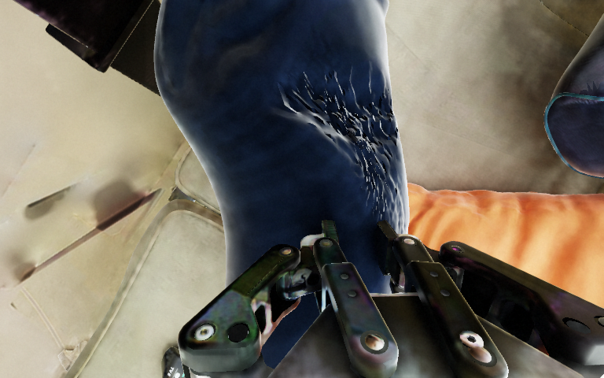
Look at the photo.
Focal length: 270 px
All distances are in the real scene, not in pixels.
Pixel x=456, y=142 and pixel x=533, y=180 are 13.6 cm apart.
Along the camera's viewing axis, pixel x=256, y=98 is 16.9 cm out.
The camera sees pixel x=446, y=372 at a depth of 6.7 cm.
The z-distance from the camera to pixel x=456, y=142 is 40.9 cm.
The z-distance from the camera to pixel x=399, y=139 is 19.1 cm.
Pixel x=399, y=139 and pixel x=482, y=156 sit about 30.3 cm from each other.
Comparing pixel x=482, y=156 and pixel x=200, y=365, the more distant object is pixel x=482, y=156.
